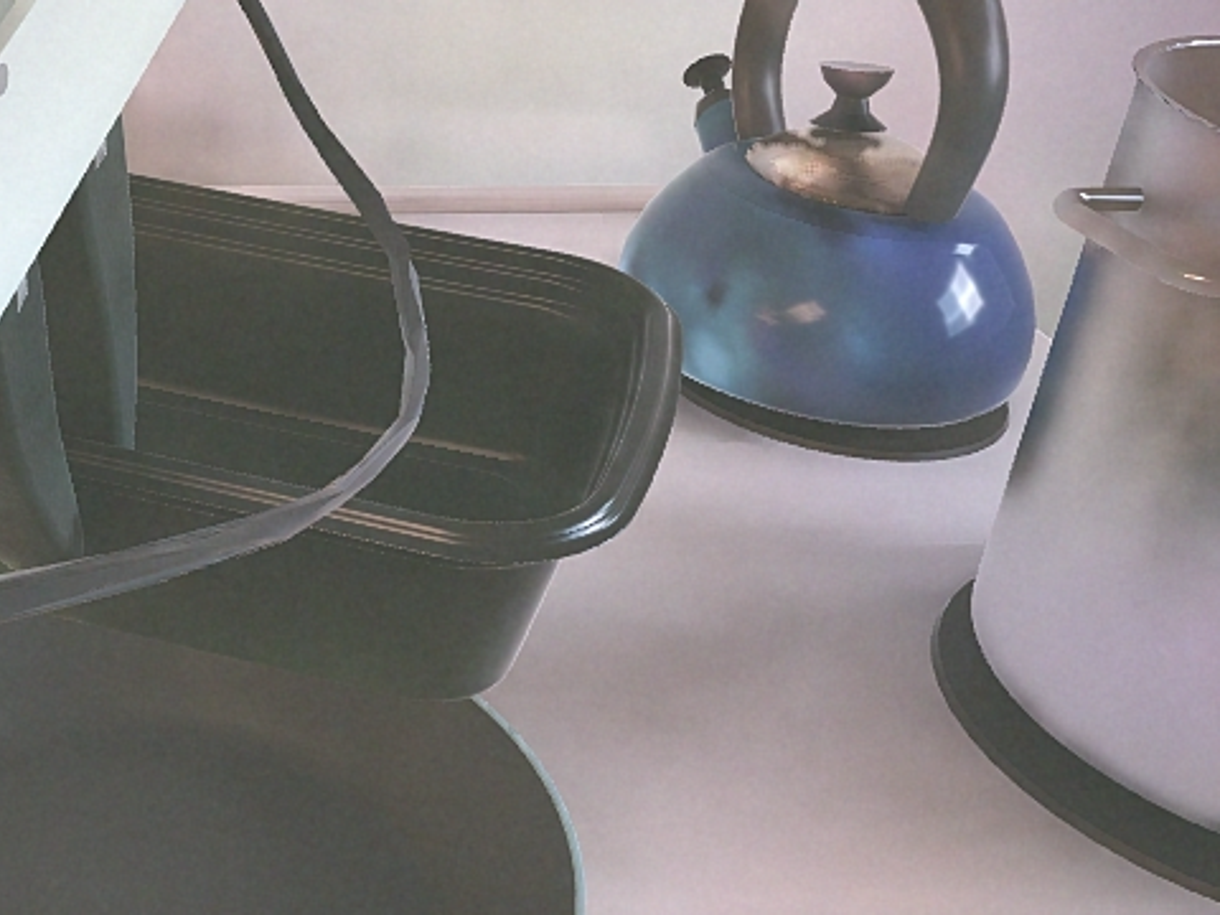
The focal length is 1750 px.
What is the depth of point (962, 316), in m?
0.832
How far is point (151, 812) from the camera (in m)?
0.532
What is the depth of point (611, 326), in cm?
42.3
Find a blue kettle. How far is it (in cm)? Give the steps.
Pixel: (814, 222)
Endpoints: (640, 213), (1000, 213)
Size in pixels = 1000 - 640 = 360 px
Physical size ~ 17.8 cm
Distance from the camera = focal length * physical size / size in pixels = 1750 * 17.8 / 360 = 86.5 cm
